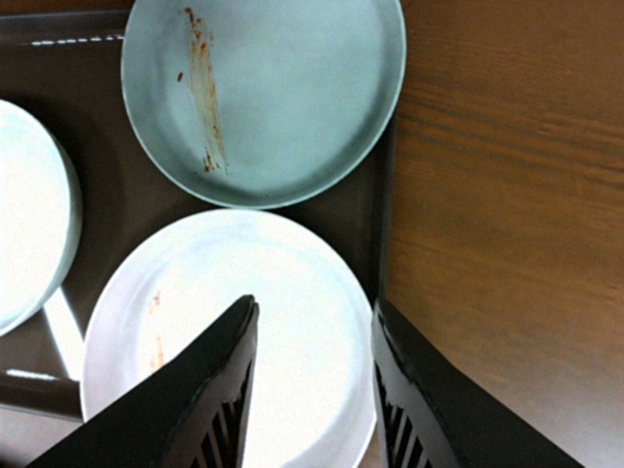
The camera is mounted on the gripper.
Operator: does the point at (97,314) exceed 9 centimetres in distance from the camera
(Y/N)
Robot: Y
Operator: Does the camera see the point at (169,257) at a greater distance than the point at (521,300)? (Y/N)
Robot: Y
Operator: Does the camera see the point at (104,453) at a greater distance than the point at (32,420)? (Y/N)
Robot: N
